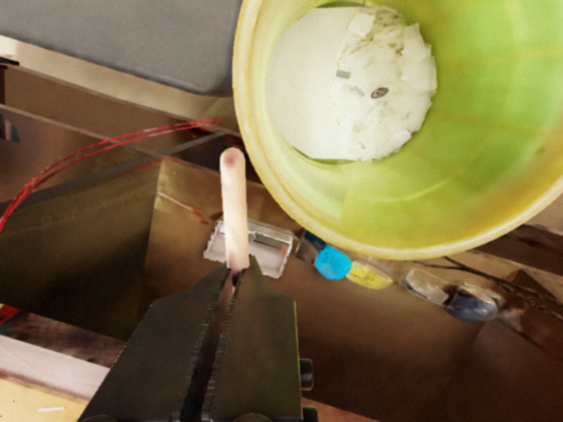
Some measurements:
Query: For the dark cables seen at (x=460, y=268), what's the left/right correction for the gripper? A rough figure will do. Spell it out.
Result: right by twenty-four centimetres
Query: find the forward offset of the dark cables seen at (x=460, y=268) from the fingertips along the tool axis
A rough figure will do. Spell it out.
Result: twenty-six centimetres
